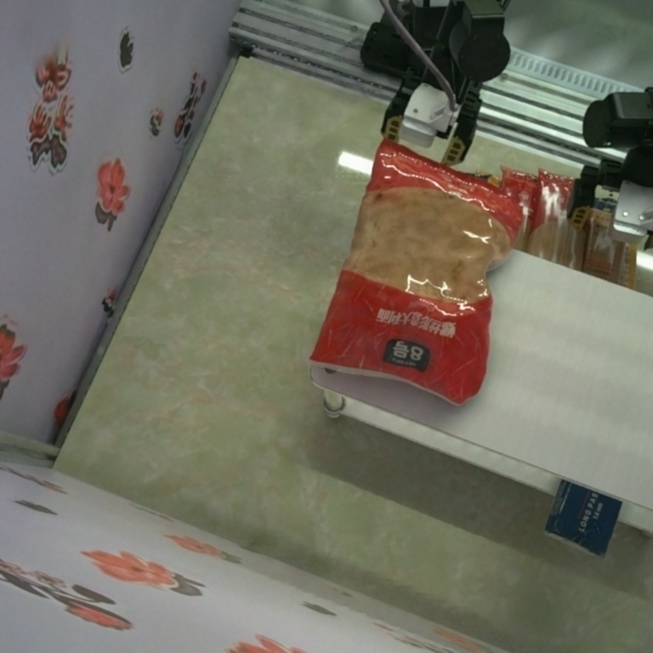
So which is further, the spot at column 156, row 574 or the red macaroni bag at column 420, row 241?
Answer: red macaroni bag at column 420, row 241
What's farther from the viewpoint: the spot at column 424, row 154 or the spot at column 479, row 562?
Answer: spot at column 424, row 154
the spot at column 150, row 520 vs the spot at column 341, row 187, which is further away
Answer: spot at column 341, row 187
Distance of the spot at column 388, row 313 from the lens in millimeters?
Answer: 675
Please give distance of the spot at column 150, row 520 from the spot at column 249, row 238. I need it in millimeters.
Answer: 446
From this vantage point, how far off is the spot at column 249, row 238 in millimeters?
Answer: 1114
